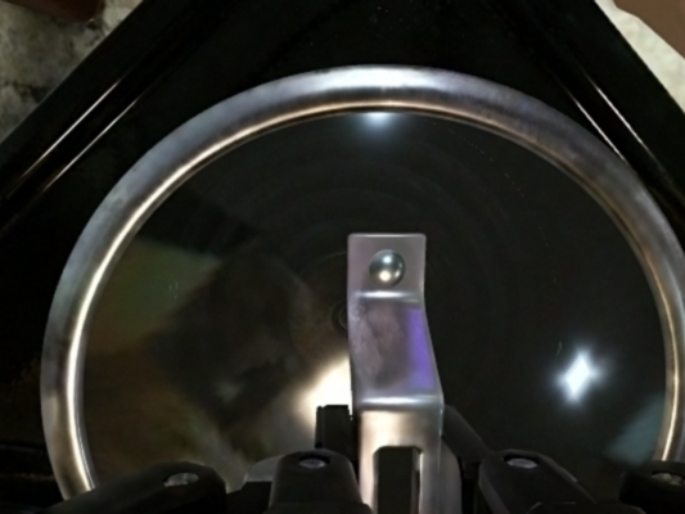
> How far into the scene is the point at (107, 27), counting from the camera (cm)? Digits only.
25.8
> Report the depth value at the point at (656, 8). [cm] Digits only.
108.9
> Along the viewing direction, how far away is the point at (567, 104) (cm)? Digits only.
21.5
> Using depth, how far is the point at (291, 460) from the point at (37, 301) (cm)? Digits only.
18.6
